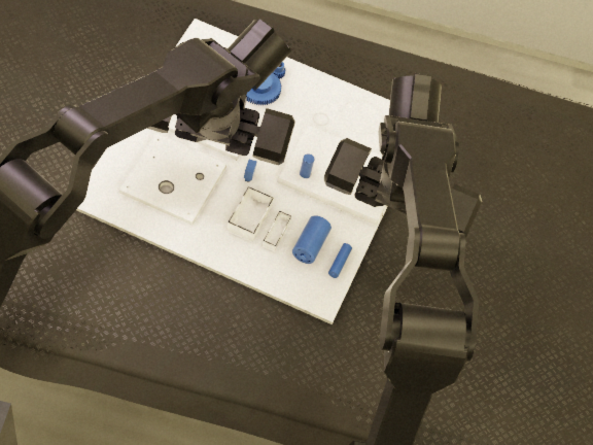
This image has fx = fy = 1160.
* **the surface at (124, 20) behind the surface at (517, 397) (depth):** 0.25 meters.
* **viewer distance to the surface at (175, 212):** 1.55 meters.
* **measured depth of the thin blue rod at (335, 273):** 1.53 meters.
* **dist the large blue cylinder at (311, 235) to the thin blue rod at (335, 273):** 0.06 meters.
